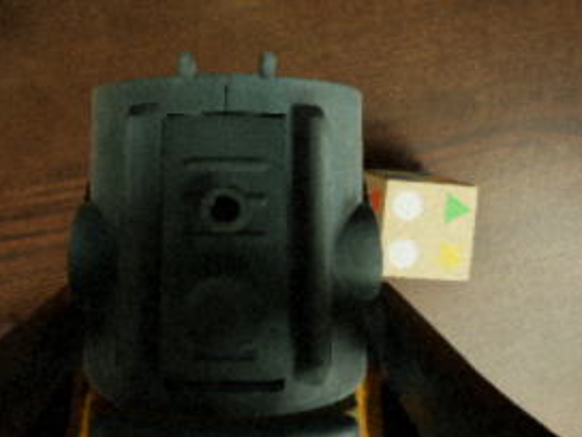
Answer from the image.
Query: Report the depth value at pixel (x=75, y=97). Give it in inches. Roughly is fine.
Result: Somewhere near 11 inches.
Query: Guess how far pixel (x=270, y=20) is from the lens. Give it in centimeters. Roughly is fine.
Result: Around 28 centimeters.
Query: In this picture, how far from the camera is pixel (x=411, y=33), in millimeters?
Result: 303 millimeters, roughly.
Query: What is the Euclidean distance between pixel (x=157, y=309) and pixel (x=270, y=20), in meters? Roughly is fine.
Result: Somewhere around 0.24 meters.
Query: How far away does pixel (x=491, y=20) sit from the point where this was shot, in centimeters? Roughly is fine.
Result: Pixel (x=491, y=20) sits about 31 centimeters away.
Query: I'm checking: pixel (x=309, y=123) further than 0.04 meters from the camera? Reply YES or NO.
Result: YES
